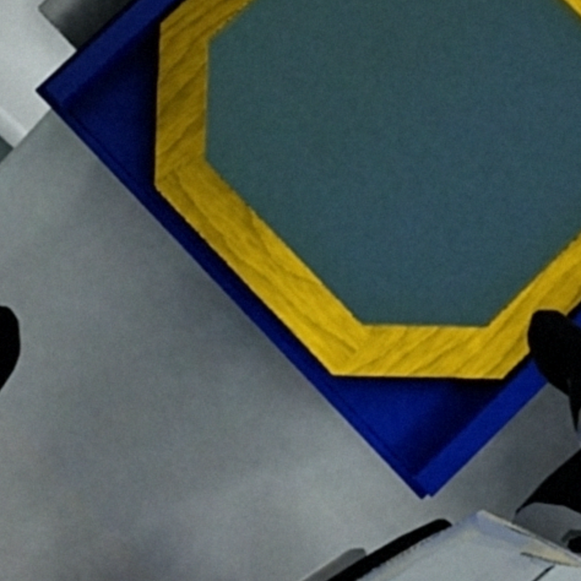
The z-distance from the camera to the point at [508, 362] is 24 centimetres.
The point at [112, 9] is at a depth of 25 centimetres.
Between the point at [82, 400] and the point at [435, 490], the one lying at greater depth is the point at [82, 400].
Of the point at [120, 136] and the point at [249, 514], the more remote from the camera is the point at [249, 514].
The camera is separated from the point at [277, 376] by 32 centimetres.
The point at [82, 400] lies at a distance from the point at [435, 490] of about 14 centimetres.
